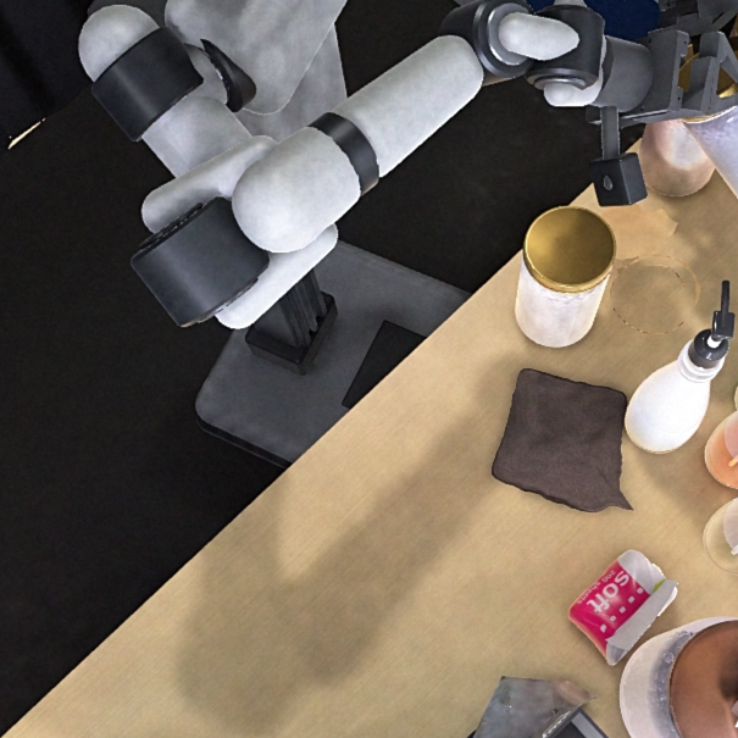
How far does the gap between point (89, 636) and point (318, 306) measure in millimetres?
851

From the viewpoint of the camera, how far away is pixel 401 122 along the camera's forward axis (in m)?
0.716

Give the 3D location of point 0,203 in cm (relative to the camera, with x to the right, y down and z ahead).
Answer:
(-90.9, -40.9, 241.7)

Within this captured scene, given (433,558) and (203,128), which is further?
(433,558)

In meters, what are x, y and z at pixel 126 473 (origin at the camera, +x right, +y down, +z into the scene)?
(-0.534, 0.231, 2.163)

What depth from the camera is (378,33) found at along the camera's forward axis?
248.3cm

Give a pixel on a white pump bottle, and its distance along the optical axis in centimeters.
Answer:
(676, 410), 94.5 centimeters

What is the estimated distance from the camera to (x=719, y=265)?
1.136 metres

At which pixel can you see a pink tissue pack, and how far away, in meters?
(621,603), 0.984 meters

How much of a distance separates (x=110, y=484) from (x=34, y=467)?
182 millimetres

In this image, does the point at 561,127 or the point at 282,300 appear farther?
the point at 561,127

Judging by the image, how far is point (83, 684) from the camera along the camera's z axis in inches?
41.03

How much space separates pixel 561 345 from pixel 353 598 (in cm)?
36.1

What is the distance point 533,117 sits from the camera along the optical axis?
236.6 centimetres

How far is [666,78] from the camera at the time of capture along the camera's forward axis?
818 millimetres

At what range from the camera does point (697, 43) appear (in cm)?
96.0

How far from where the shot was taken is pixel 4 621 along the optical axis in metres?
2.079

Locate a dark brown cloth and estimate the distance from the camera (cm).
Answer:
[562, 431], 108.3 cm

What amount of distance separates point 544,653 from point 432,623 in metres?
0.117

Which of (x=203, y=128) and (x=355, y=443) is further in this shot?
(x=355, y=443)
